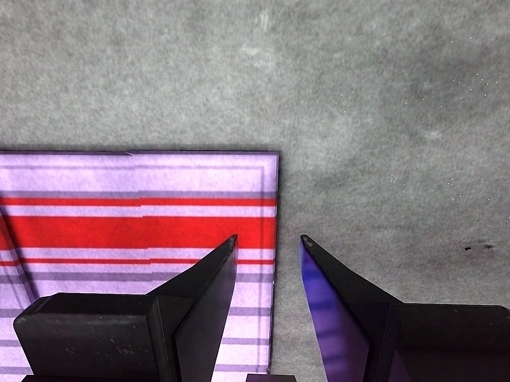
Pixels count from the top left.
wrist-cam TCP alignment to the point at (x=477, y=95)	right: 10 cm and up: 7 cm
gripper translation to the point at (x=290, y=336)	right: 2 cm, down: 9 cm and forward: 2 cm
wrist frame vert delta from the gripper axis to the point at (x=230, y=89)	up: 7 cm
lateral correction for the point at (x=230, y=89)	left
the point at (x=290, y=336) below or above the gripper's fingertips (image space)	below
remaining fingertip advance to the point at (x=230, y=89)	2 cm
